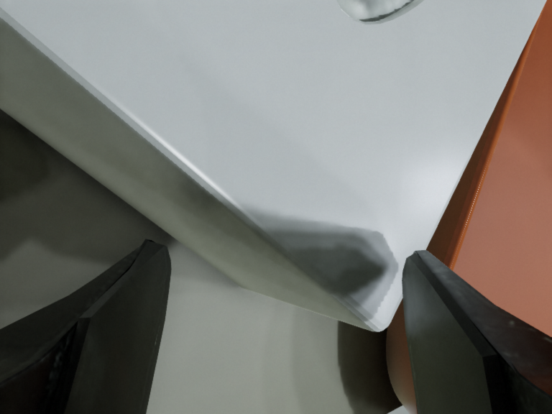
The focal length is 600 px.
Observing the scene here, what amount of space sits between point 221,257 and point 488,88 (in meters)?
0.091

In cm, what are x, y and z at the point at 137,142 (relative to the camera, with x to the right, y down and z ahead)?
(-2.6, -1.2, 11.3)

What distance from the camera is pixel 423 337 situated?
126 millimetres

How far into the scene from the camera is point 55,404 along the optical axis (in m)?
0.087

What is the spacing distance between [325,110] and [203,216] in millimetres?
37

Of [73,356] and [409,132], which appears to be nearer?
[73,356]

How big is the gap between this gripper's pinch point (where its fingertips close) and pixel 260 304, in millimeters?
69

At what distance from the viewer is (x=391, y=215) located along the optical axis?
5.96 inches

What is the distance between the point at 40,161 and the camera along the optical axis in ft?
0.515

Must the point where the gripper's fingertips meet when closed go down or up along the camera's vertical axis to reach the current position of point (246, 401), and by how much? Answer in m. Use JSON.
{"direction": "down", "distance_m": 0.058}

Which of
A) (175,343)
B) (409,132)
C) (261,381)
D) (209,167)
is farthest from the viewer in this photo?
(261,381)

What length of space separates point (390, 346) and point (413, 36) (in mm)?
136

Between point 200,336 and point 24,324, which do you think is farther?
point 200,336

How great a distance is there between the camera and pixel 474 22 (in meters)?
0.166

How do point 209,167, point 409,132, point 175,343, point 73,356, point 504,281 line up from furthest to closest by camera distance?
1. point 504,281
2. point 175,343
3. point 409,132
4. point 209,167
5. point 73,356

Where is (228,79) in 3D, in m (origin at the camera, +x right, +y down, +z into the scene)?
(-0.009, -0.025, 0.118)

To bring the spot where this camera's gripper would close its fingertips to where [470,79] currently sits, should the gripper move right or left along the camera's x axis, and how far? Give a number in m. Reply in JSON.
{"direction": "right", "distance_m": 0.053}

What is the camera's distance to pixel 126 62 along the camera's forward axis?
10.5 cm

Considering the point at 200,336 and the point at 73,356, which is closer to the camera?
the point at 73,356

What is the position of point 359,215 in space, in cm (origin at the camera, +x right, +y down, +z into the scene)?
(2.0, 0.2, 14.4)

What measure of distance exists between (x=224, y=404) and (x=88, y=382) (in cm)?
11.3

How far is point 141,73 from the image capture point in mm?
107

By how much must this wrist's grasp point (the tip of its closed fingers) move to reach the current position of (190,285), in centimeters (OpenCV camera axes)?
(-2.9, 1.6, 4.6)

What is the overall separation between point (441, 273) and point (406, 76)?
0.054m

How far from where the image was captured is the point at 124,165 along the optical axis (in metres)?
0.135

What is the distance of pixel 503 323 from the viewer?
0.098 m

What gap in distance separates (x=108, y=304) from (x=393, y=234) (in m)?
0.078
